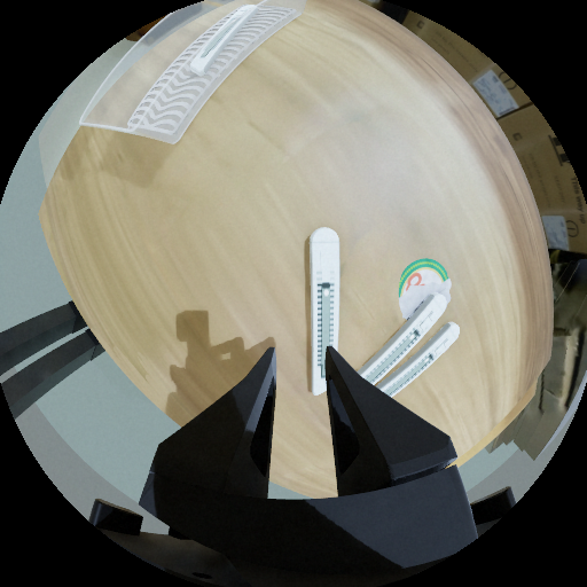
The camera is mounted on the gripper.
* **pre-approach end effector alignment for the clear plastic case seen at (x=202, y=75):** 0.080m to the left, 0.194m up
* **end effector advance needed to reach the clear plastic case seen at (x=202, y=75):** 0.090m
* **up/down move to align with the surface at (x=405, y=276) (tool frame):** 0.011m up
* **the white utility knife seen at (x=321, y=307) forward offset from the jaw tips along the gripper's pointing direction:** 0.063m
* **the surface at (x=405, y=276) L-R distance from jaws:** 0.097m to the right
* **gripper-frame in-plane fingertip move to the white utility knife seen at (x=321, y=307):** 0.018m to the right, 0.010m down
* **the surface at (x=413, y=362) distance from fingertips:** 0.144m
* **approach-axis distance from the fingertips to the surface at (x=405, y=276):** 0.080m
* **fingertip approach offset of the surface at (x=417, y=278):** 0.079m
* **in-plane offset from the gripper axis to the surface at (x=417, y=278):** 0.111m to the right, 0.010m up
